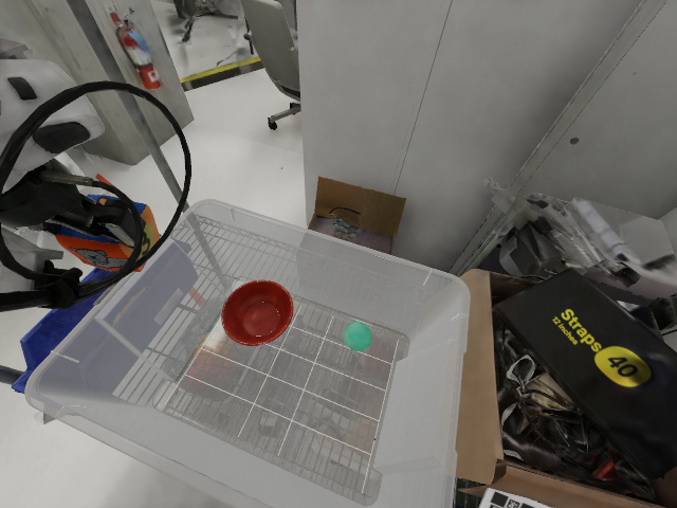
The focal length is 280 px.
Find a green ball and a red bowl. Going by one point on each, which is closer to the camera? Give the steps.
Green ball: at (353, 340), depth ≈ 61.3 cm
Red bowl: at (251, 307), depth ≈ 69.6 cm
Depths: 61.3 < 69.6
Closer: green ball
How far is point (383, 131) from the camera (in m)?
1.127
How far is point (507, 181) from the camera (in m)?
1.081
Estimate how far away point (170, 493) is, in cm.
102.7
